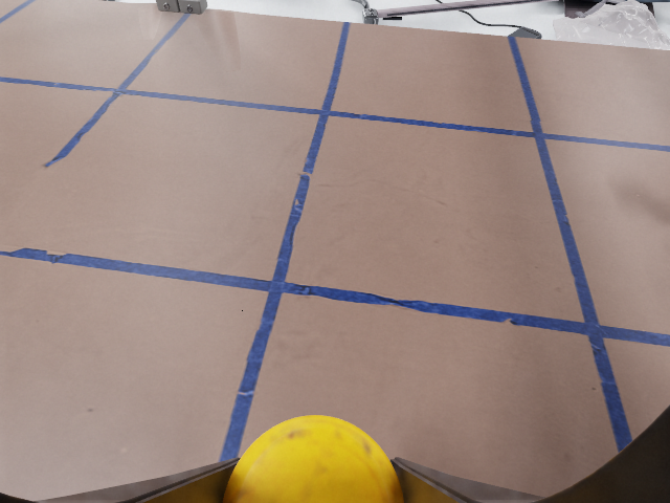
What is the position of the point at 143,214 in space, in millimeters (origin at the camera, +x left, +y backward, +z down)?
(169, -371, -33)

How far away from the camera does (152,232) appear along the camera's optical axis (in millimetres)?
358

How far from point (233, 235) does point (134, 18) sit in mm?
465

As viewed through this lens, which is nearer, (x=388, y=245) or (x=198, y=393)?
(x=198, y=393)

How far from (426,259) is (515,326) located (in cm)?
8.4

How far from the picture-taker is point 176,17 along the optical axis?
621 millimetres

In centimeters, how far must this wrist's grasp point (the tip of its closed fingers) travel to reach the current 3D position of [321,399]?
16.6

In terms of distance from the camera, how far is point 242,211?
377mm

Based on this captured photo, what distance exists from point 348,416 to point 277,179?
230 mm

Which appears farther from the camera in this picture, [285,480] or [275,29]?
[275,29]

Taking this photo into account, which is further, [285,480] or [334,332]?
[334,332]

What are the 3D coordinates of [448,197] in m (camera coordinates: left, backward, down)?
(-0.107, -0.395, -0.051)

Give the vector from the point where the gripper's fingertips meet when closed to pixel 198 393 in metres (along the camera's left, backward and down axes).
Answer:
(0.083, -0.163, 0.034)

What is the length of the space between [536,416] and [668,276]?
0.182 m

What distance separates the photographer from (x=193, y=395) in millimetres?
272

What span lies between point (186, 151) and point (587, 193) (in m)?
0.397

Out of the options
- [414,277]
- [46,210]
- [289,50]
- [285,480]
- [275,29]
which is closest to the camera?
[285,480]

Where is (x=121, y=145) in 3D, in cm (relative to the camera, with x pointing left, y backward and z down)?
(21.8, -43.1, -10.9)

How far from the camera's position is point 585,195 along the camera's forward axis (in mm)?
401

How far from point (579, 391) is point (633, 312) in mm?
89

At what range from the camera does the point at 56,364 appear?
0.929ft

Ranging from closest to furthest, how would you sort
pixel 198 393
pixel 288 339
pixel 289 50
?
1. pixel 198 393
2. pixel 288 339
3. pixel 289 50

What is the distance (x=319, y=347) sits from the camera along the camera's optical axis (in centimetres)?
29.6

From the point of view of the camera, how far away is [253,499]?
0.280 ft

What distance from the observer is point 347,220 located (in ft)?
1.223

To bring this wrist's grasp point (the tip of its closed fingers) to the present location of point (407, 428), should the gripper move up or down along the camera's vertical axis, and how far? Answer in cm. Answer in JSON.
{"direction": "down", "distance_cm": 5.2}

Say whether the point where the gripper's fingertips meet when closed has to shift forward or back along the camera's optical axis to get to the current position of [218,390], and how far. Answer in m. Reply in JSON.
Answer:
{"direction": "forward", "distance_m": 0.164}
